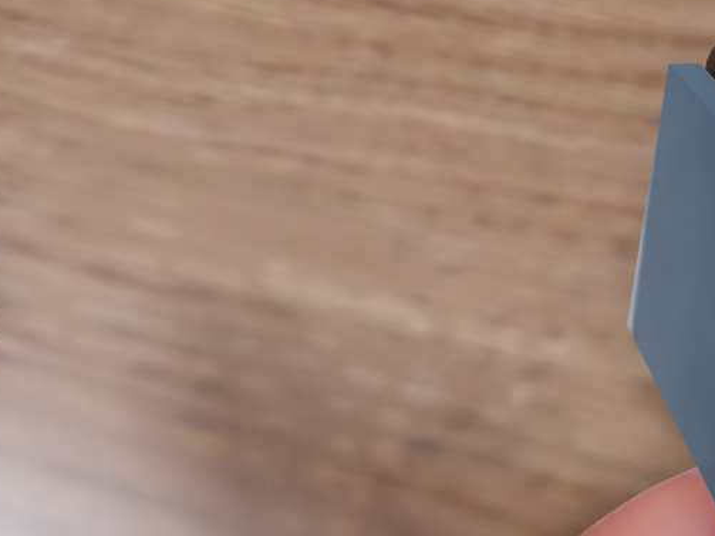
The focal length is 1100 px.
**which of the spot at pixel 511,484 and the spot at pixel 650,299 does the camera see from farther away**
The spot at pixel 511,484, by depth.

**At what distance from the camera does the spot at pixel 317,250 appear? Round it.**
Approximately 5 inches.

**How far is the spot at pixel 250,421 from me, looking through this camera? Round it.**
Approximately 5 inches.

